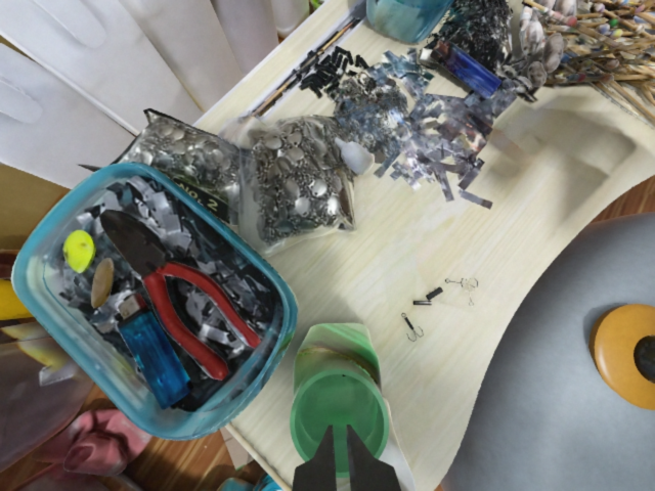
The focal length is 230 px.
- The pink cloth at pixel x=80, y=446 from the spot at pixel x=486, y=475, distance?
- 618 mm.
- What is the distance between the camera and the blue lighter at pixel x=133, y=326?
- 167 mm.
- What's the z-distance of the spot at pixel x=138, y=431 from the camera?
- 441 mm.
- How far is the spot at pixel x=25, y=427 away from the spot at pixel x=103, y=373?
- 394 mm.
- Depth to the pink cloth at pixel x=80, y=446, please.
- 393 mm.
